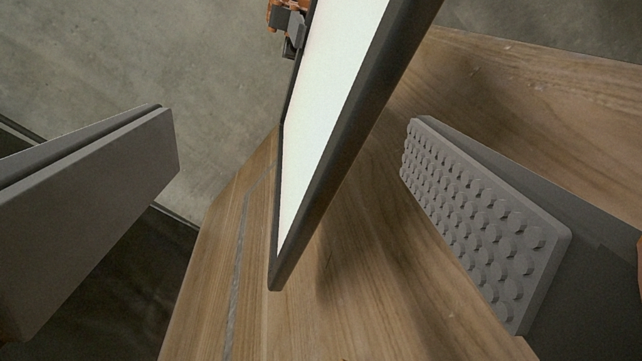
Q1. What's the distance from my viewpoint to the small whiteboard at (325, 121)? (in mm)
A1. 179 millimetres

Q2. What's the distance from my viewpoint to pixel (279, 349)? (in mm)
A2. 322 millimetres

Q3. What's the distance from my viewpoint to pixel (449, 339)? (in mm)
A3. 197 millimetres

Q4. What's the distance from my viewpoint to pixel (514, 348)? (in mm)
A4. 168 millimetres

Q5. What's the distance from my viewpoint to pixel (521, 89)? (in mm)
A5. 262 millimetres

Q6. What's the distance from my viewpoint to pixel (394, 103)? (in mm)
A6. 419 millimetres

